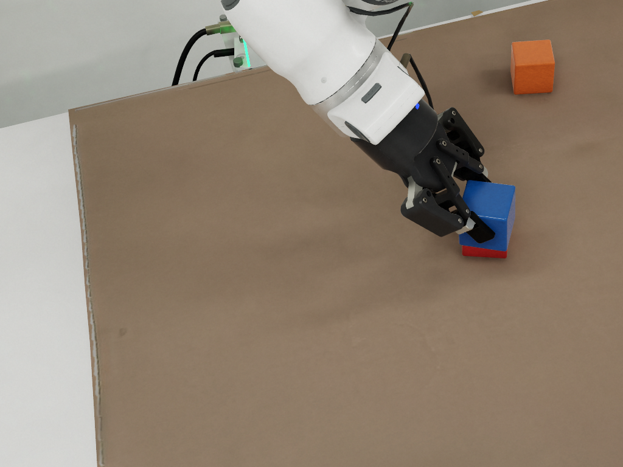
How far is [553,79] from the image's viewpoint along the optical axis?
1.253 meters

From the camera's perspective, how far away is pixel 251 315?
41.48 inches

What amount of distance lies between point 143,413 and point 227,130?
42.6cm

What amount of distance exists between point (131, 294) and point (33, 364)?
0.131 m

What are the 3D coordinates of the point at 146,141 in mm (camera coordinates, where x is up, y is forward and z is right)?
(121, 1267, -215)

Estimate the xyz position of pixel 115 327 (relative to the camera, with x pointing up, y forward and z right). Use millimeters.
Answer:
(-103, 1065, -215)

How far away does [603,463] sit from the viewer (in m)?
0.890

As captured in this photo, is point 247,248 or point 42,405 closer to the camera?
point 42,405

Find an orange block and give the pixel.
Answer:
(527, 72)

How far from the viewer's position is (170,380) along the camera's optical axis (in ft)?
3.310

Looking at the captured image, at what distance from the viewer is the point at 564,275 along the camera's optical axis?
1040mm

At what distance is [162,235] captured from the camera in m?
1.150

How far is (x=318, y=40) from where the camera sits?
32.95 inches

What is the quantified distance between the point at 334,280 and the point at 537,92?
38.7cm

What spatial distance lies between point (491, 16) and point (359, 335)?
57.0cm

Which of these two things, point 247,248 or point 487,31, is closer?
point 247,248

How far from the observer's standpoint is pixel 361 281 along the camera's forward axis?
1067 millimetres

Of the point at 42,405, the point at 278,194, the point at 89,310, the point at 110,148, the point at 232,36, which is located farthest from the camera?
the point at 232,36
